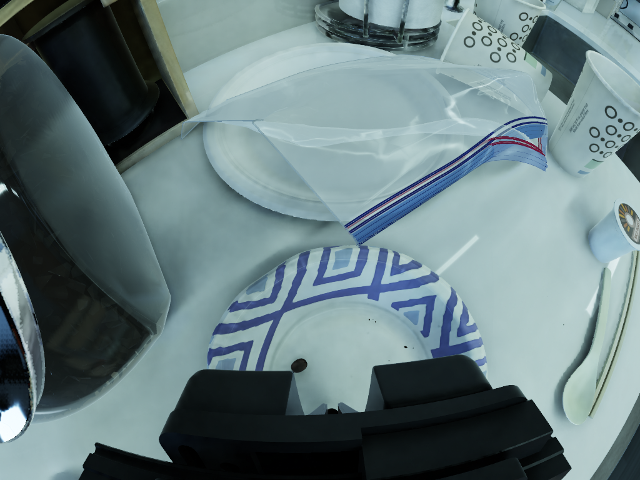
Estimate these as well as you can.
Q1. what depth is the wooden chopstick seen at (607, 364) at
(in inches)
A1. Depth: 6.0 inches.

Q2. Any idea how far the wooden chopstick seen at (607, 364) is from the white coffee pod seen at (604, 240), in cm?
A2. I get 10.6 centimeters.

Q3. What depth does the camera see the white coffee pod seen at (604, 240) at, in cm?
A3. About 18.0 centimeters.

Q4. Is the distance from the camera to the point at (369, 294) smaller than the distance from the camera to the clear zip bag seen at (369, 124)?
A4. No

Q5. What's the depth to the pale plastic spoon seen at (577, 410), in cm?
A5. The pale plastic spoon seen at (577, 410) sits about 13.9 centimeters away.

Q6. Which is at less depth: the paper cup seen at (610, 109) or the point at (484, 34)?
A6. The paper cup seen at (610, 109) is nearer.

